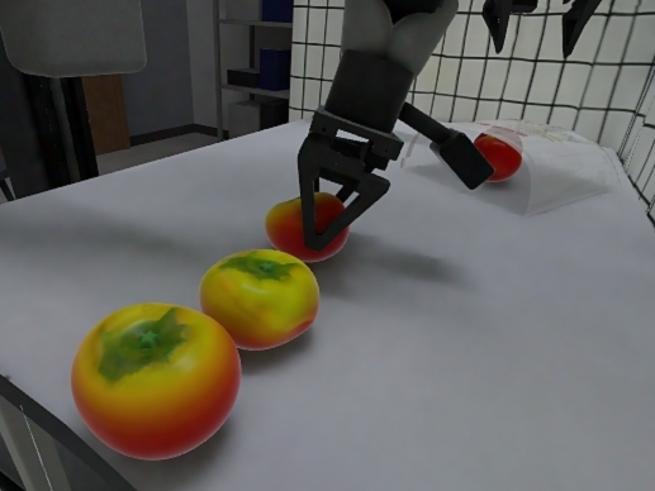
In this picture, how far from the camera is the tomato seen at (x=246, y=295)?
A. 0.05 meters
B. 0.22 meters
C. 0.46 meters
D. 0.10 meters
B

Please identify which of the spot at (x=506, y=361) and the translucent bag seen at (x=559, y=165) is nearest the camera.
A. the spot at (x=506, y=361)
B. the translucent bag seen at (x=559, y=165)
A

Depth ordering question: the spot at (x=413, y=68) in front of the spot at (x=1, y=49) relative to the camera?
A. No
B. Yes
B

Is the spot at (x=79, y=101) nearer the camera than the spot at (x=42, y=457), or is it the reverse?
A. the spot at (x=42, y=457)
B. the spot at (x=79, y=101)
A

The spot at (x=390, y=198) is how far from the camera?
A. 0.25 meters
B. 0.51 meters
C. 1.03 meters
B

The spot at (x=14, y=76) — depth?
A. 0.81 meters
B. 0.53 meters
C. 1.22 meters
B

